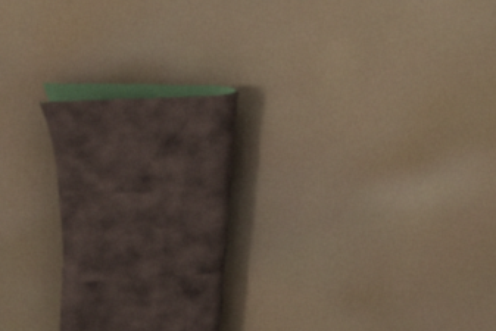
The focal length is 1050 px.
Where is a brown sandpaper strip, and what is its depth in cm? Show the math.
Pixel: (165, 297)
Opposite edges: (62, 294), (222, 296)
Apparent size = sqrt((222 - 62)**2 + (296 - 294)**2) = 160 px
Physical size ~ 1.9 cm
Depth = focal length * physical size / apparent size = 1050 * 1.9 / 160 = 12.5 cm
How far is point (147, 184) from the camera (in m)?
0.113
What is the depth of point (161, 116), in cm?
10.8
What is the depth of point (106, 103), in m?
0.106
